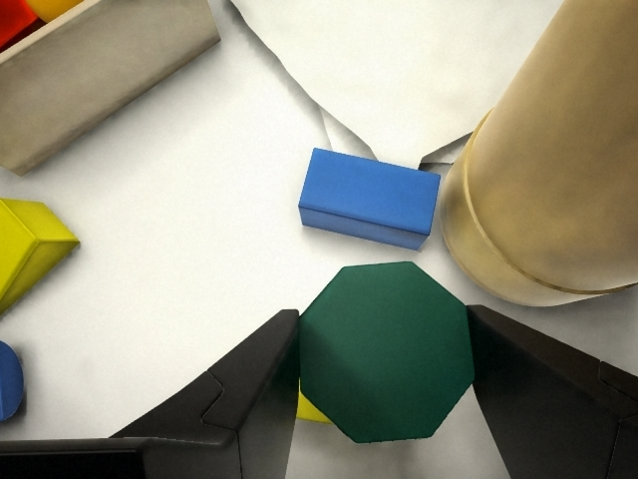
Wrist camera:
How far from the camera would you say the blue block at (389, 193) is? Answer in inches. Round it. Digits only.
Answer:
8
Pixel (377, 100) vs the green octagonal block at (383, 371): is the first one nearer the camera?
Answer:
Nope.
From this vantage point, how far off is pixel (273, 285)? Answer in inches. Round it. Digits only.
Answer:
9
What is the depth value of pixel (127, 181)? Answer in inches. Round it. Digits only.
Answer:
10
